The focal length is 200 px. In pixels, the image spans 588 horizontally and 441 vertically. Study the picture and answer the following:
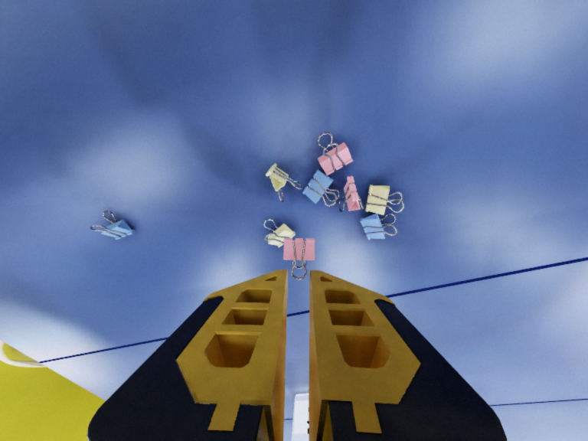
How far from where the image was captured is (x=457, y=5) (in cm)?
7.3

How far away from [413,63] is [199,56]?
8.9 centimetres

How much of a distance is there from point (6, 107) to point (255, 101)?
0.410 ft

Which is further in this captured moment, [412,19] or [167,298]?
[167,298]

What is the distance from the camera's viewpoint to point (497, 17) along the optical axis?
7.3 cm

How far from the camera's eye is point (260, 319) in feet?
0.20

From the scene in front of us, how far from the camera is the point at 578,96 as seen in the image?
8.3 cm

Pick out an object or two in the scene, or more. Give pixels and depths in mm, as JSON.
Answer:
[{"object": "pink binder clip", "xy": [298, 249], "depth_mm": 92}, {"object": "yellow binder clip", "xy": [381, 200], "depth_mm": 103}, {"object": "blue binder clip", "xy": [318, 188], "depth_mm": 103}]

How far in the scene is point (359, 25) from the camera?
77 mm

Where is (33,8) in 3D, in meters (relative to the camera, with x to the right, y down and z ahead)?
(-0.105, -0.085, 0.080)

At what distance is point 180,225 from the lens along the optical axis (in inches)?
4.97

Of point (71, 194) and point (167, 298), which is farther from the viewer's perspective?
point (167, 298)

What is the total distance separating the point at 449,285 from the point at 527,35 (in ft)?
0.44

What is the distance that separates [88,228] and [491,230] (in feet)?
0.83

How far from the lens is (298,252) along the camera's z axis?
0.302 feet

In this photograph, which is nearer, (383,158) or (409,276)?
(383,158)

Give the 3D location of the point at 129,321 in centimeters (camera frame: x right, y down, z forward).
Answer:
(-15.0, 9.2, 18.0)

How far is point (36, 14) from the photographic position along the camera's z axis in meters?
0.08
